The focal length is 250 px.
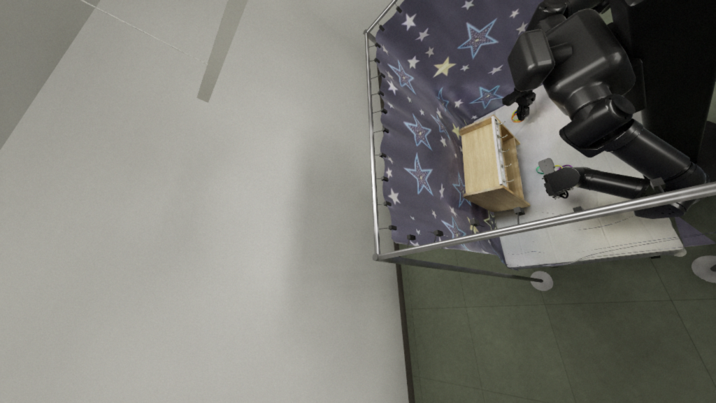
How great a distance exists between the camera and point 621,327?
147.6 cm

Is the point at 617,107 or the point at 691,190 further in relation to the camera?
the point at 617,107

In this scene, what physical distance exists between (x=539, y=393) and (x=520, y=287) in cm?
68.4

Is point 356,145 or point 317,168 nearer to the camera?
point 317,168

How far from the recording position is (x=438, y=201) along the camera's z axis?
3.644ft

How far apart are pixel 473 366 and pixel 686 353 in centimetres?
120.7

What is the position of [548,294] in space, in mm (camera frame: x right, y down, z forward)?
(1376, 674, 1773)

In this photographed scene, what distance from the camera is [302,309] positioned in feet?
6.31

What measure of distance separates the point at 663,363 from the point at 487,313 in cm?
92.3

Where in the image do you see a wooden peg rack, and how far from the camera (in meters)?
(491,169), 1.229 meters

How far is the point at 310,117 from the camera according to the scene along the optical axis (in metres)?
2.69

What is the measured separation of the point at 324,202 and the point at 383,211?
0.86 meters

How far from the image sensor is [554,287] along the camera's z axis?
1.76 m

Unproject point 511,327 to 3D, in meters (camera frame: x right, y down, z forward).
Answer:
(1.185, 0.969, 1.895)

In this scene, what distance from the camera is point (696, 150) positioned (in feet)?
3.68

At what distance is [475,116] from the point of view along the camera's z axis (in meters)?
1.72

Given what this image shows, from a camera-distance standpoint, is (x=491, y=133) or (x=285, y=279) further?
(x=285, y=279)

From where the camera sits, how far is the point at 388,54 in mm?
1208
